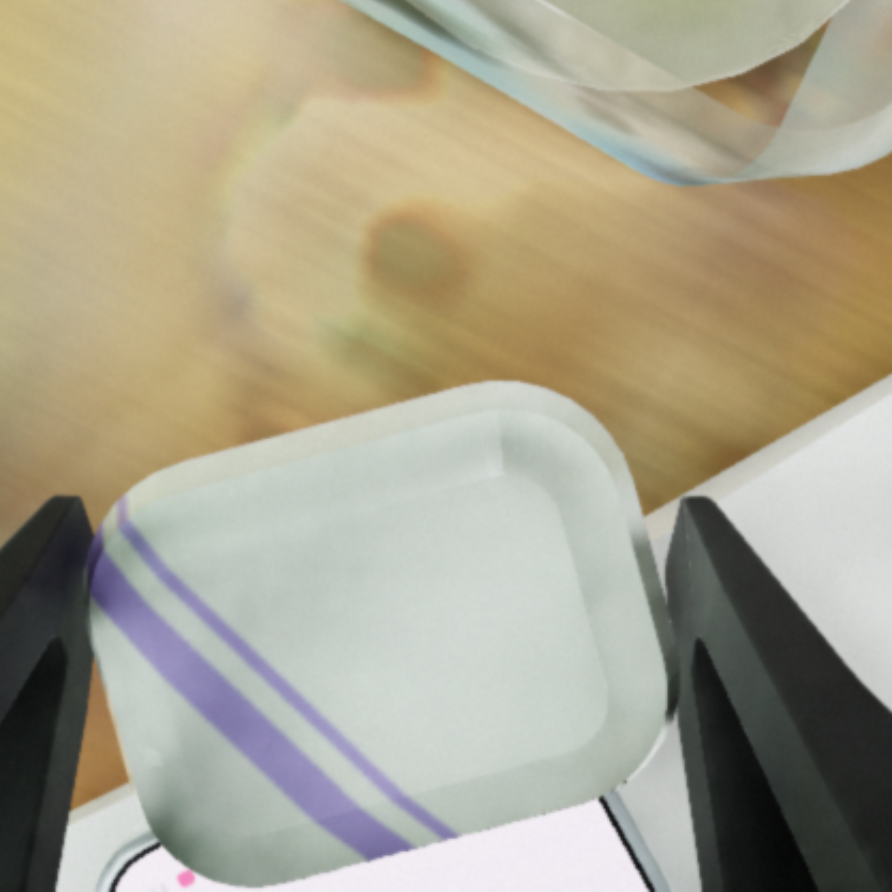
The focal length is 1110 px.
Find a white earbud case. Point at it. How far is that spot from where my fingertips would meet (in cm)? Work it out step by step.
Where the fingertips would meet: pixel (382, 527), depth ≈ 12.7 cm
White earbud case: pixel (383, 694), depth ≈ 11.4 cm
Ahead = object depth − fingertip depth = 11.4 − 12.7 = -1.3 cm
Right of the fingertips ≈ 0.1 cm
Down from the fingertips ≈ 1.5 cm
Straight-line distance = √(ahead² + right² + down²) = √((-1.3)² + 0.1² + 1.5²) = 2.0 cm
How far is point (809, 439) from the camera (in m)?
0.16
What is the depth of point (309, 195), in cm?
17.4
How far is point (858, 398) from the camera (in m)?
0.17
